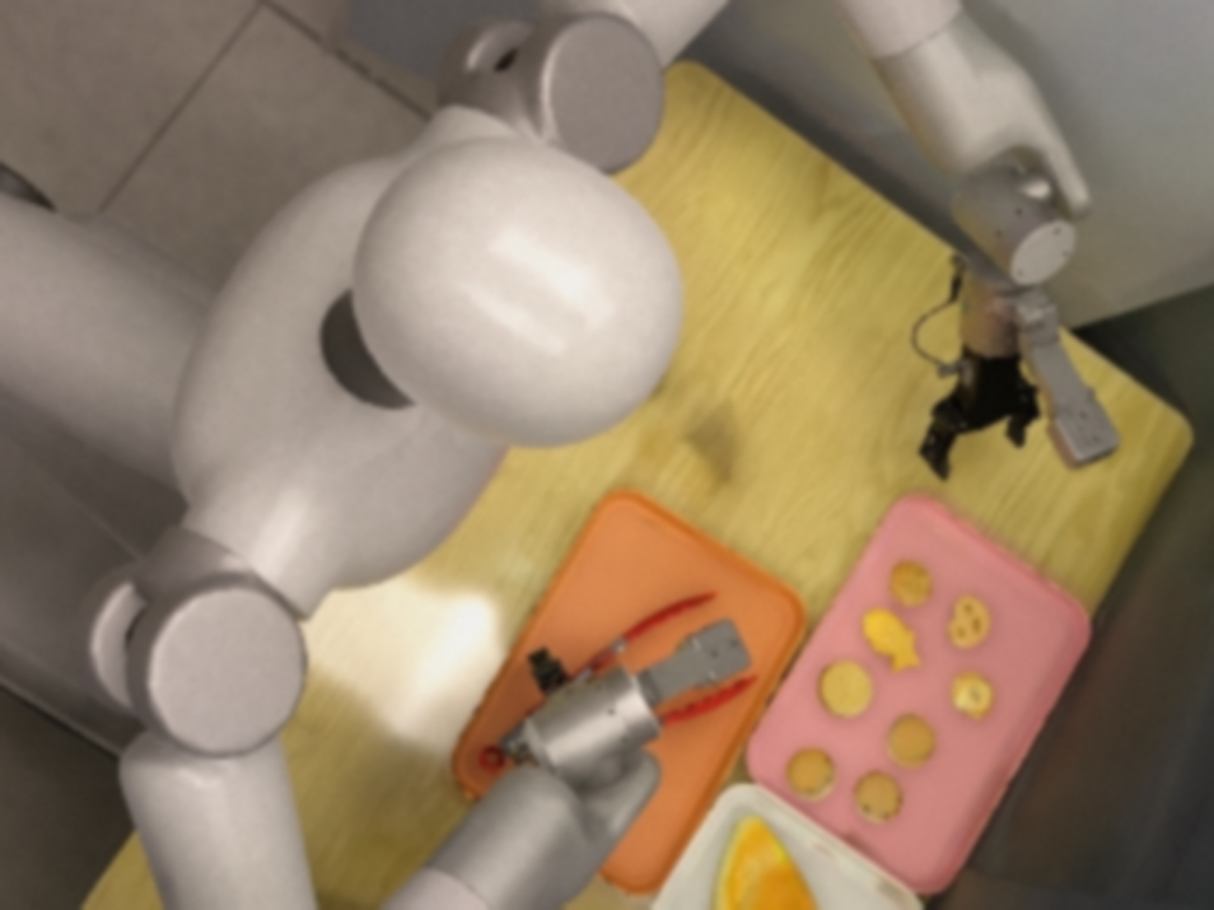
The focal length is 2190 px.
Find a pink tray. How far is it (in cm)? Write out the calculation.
Position in the image: (918, 855)
Opposite edges: (835, 836), (1007, 549)
Span in the image = √((1007 - 835)² + (836 - 549)²) = 335 px
Real span ≈ 30.2 cm
Distance from the camera = focal length · real span / span in the image = 2190 · 30.2 / 335 = 197.4 cm
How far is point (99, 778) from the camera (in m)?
2.507
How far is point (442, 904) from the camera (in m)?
1.435
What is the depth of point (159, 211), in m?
2.648
